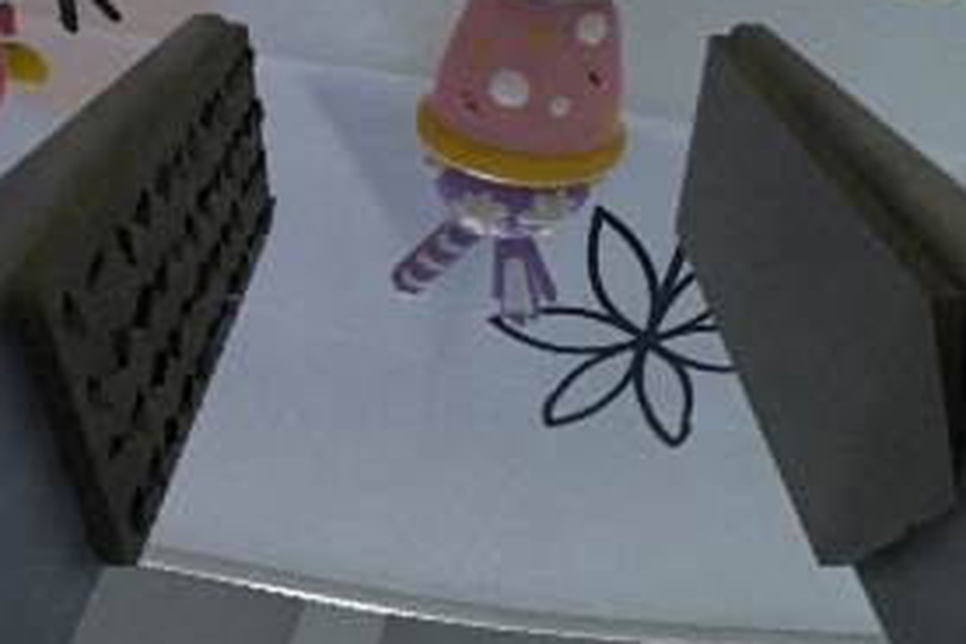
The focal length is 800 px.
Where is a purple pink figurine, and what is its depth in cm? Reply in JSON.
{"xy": [554, 29], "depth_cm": 15.0}
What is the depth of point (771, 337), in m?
0.067
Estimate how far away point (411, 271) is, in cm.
19.5
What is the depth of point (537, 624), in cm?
52.8
